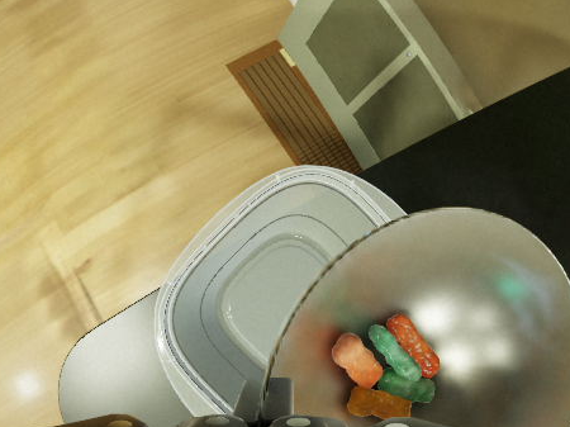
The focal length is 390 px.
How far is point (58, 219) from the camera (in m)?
0.943
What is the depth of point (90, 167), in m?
0.955
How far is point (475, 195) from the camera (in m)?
0.329
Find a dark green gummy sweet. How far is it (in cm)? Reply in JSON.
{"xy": [392, 382], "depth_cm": 15.8}
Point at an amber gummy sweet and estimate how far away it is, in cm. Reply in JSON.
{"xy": [381, 406], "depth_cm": 15.4}
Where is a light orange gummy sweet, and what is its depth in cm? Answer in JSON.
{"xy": [365, 364], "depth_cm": 15.2}
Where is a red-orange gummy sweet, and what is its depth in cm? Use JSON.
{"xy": [399, 323], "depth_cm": 15.7}
